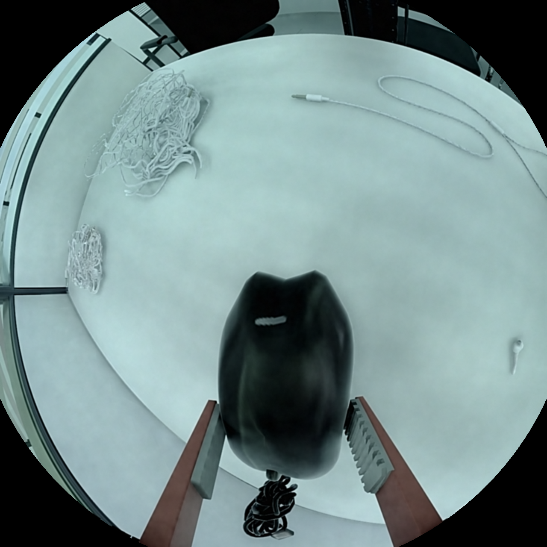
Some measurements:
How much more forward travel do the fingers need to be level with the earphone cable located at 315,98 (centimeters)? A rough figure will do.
7 cm
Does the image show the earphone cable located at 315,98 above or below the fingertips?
above
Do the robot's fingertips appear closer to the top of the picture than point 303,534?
yes
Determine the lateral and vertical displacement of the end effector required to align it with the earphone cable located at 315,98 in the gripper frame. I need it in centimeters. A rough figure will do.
right 3 cm / up 20 cm
